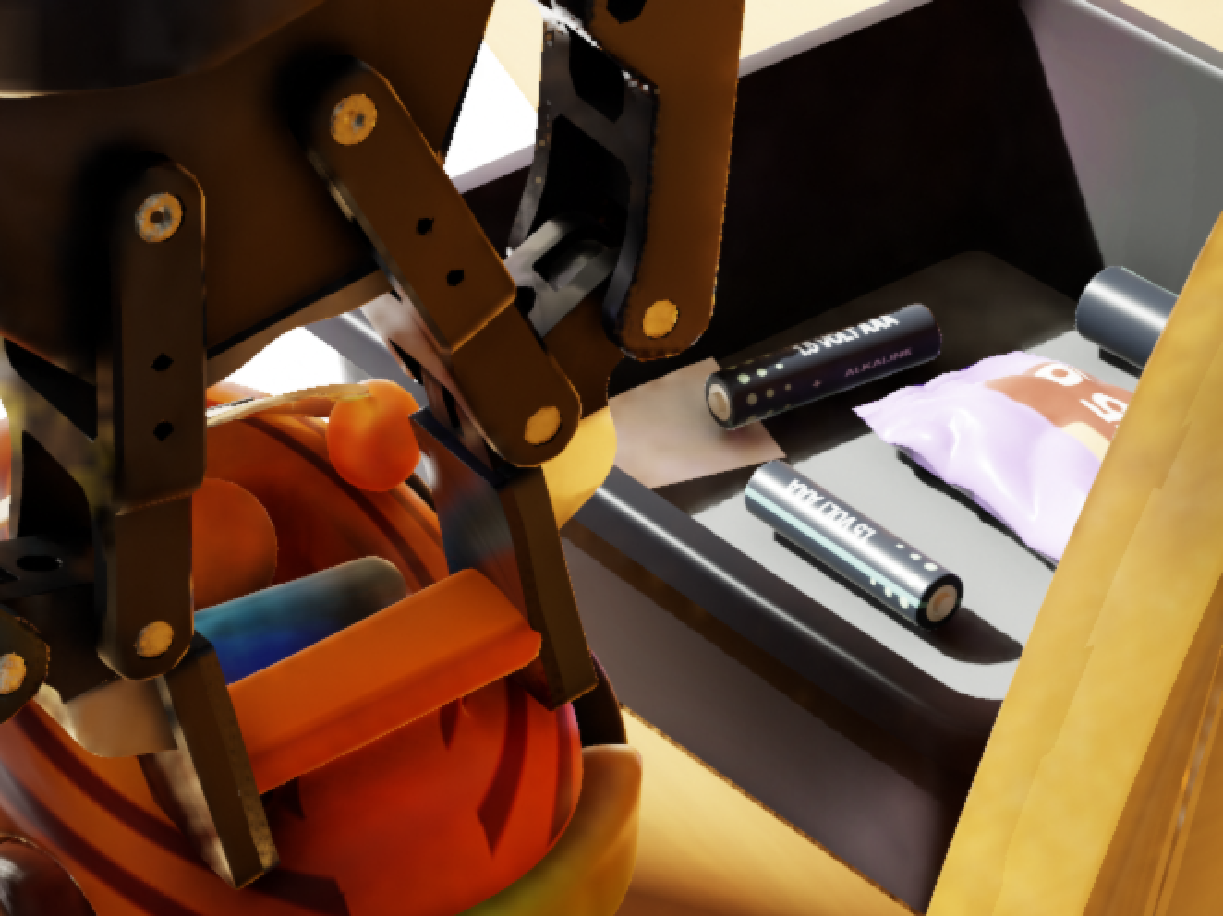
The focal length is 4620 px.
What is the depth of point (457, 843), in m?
0.588
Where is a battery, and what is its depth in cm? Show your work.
Position in the image: (898, 564)
Edges: (836, 570), (870, 519)
Apparent size = √((870 - 836)² + (570 - 519)²) = 61 px
Actual size ≈ 1.0 cm
Depth = focal length × actual size / apparent size = 4620 × 1.0 / 61 = 75.7 cm
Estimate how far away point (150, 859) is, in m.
0.589
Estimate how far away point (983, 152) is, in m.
0.840
